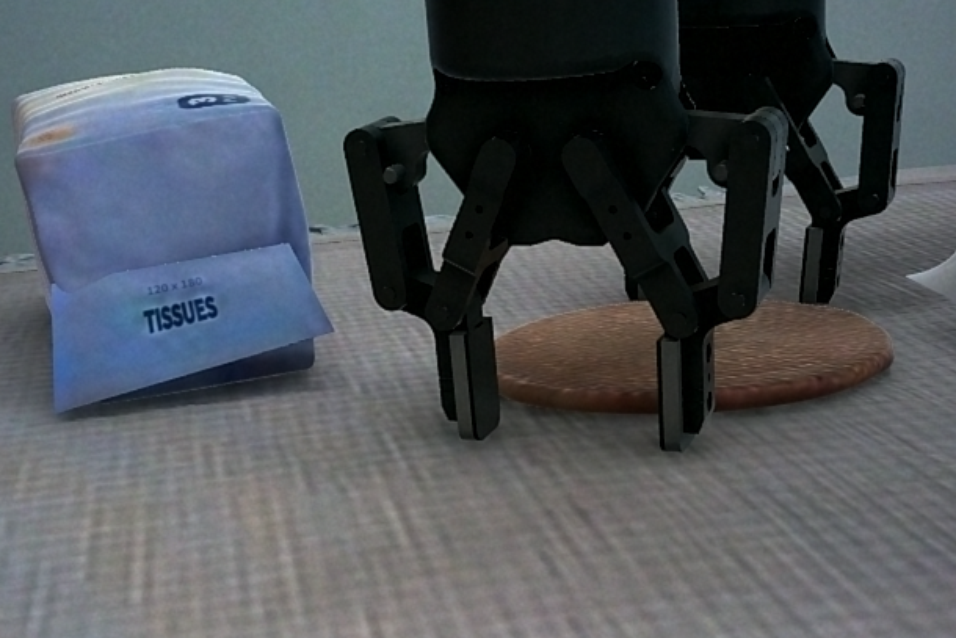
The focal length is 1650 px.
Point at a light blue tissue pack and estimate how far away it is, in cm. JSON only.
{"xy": [154, 248], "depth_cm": 61.8}
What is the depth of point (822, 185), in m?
0.664
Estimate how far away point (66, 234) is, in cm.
60.5
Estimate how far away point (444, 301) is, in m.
0.529
